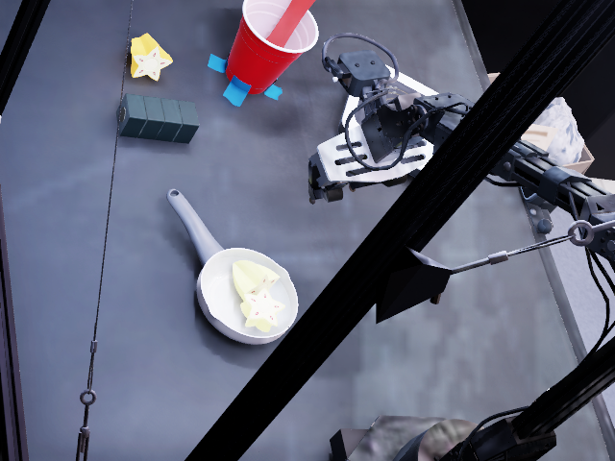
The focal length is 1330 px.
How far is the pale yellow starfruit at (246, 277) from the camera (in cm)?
150.5
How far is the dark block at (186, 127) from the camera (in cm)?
159.0
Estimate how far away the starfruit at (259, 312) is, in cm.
147.8
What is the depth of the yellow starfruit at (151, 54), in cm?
162.9
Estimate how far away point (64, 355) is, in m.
1.353
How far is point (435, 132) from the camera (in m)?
1.270
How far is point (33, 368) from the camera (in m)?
1.329
